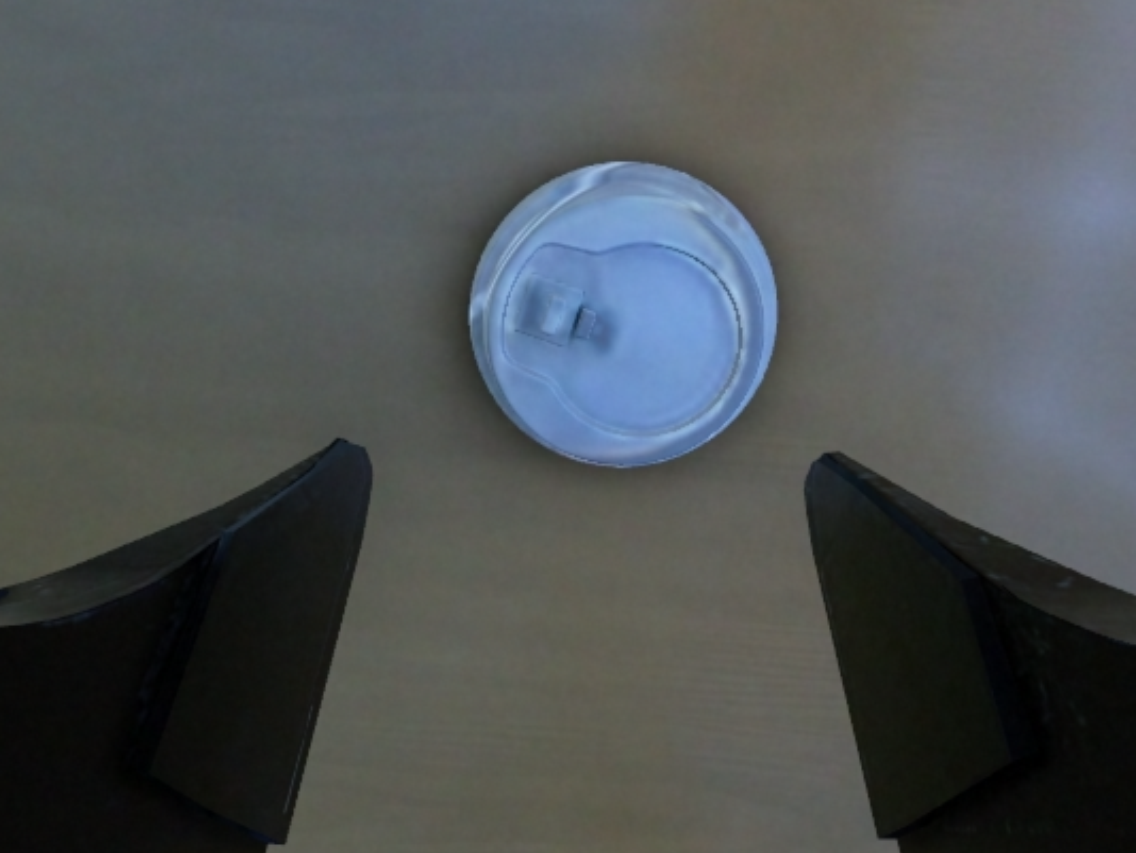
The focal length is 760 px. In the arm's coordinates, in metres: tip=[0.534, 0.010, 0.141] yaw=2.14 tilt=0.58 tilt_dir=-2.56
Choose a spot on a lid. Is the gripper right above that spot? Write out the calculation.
Lid: pixel (649, 303)
Going straight down, the gripper lands at: (586, 367)
Error right in the picture ≈ 0.014 m
Error up in the picture ≈ 0.017 m
Picture right, in the arm's axes = (cos(yaw), sin(yaw)) = (cos(2.14), sin(2.14)) = (-0.539, 0.842)
Picture up, in the arm's axes = (-sin(yaw), cos(yaw)) = (-0.842, -0.539)
Move = error right · picture right + error up · picture up = 0.014 · (-0.539, 0.842) + 0.017 · (-0.842, -0.539) = (-0.022, 0.003) m
Goal = tip + move = (0.534, 0.010) + (-0.022, 0.003) = (0.512, 0.013) m
Distance to move = √((-0.022)² + 0.003²) = 0.022 m
Lined up (within 0.02 m)? 0.022 ≥ 0.02, so no
